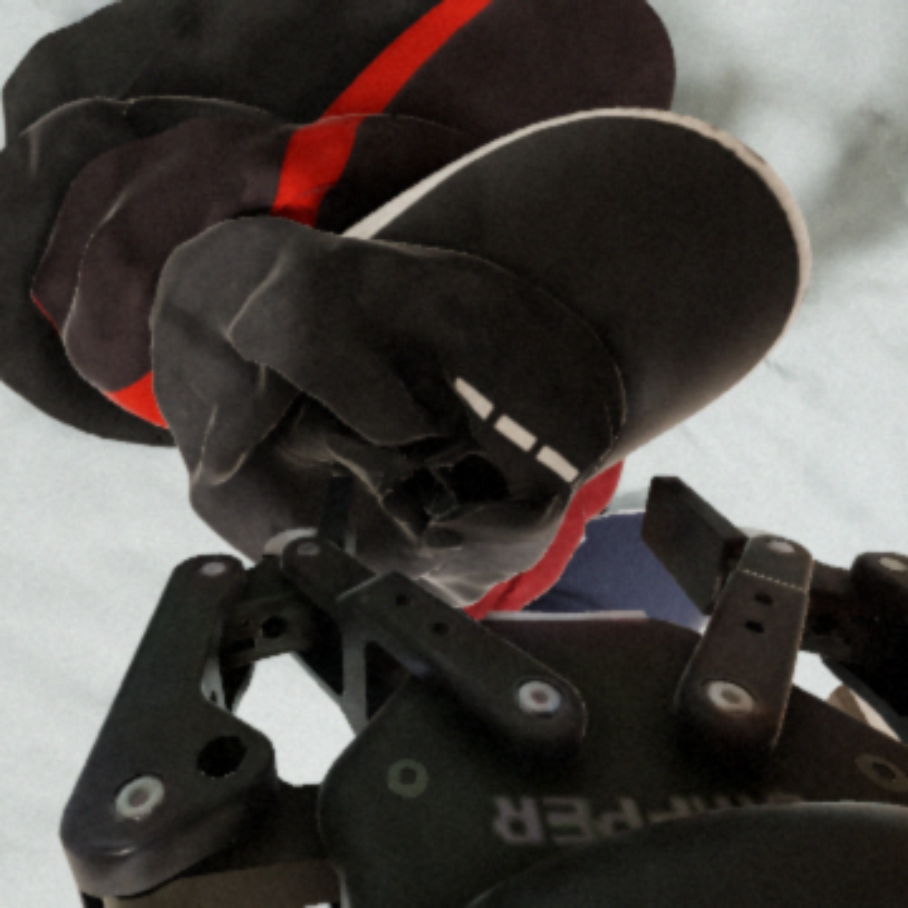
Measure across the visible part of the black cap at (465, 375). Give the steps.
True span ≈ 21.7 cm
Edge pixels: (184, 464), (809, 268)
Span in pixels = √((809 − 184)² + (464 − 268)²) = 655 px
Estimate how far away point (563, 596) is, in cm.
33.8
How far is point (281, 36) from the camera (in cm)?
21.8
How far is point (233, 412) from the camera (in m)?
0.200
